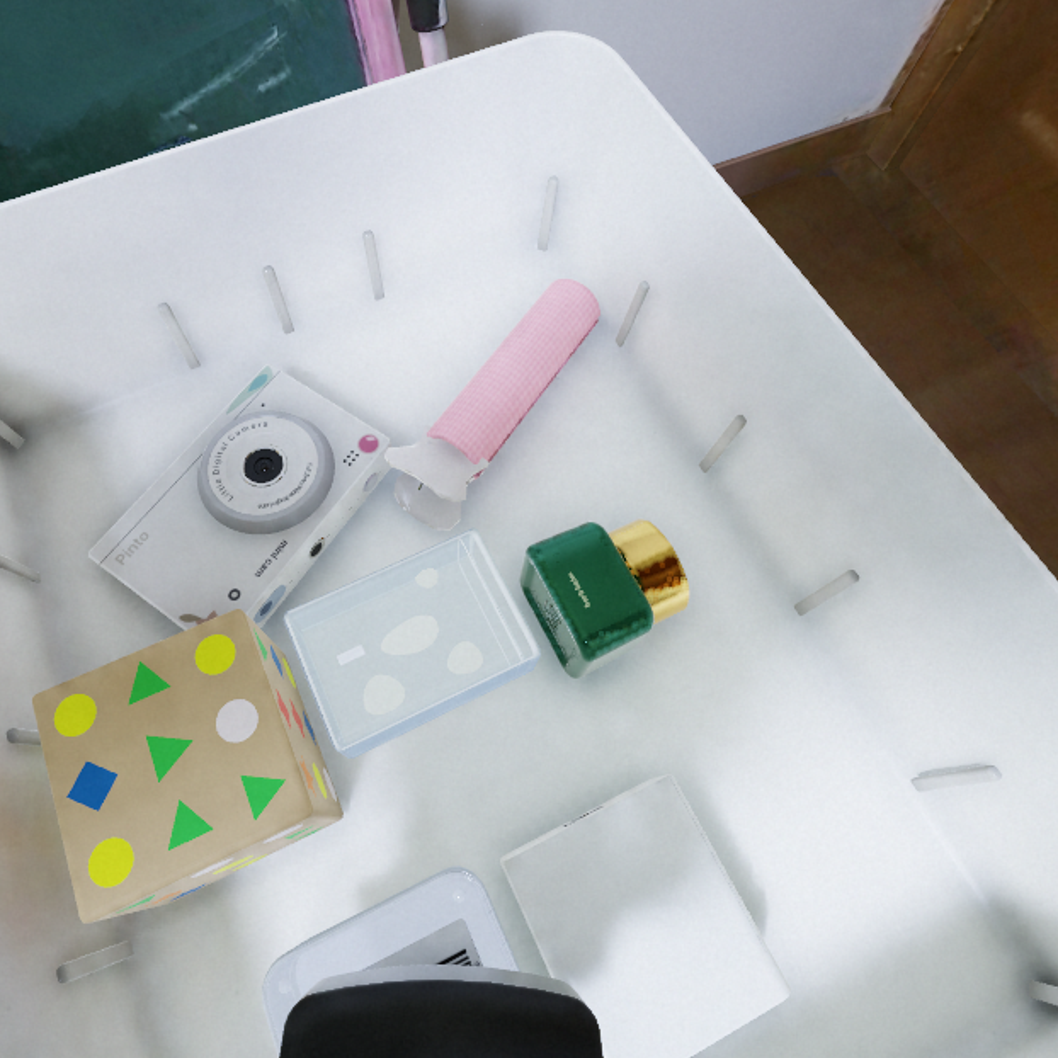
How wide does the translucent container measure?
A) 64 mm B) 112 mm C) 37 mm D) 194 mm
=> A) 64 mm
The translucent container or the patterned cube, farther from camera?
A) the translucent container B) the patterned cube
=> A) the translucent container
closer one? the pink cylinder at x=560, y=325 / the white charger plug
A) the pink cylinder B) the white charger plug
=> B) the white charger plug
